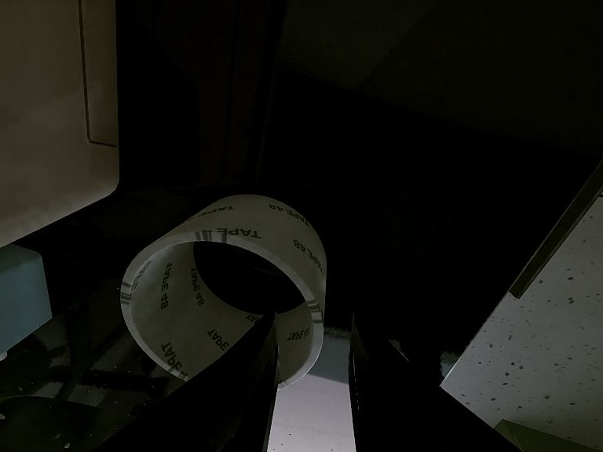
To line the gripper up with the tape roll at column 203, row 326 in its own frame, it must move 2.2 cm down.
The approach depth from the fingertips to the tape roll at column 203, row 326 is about 2.3 cm.
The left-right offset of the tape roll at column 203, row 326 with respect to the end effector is 5.8 cm left.
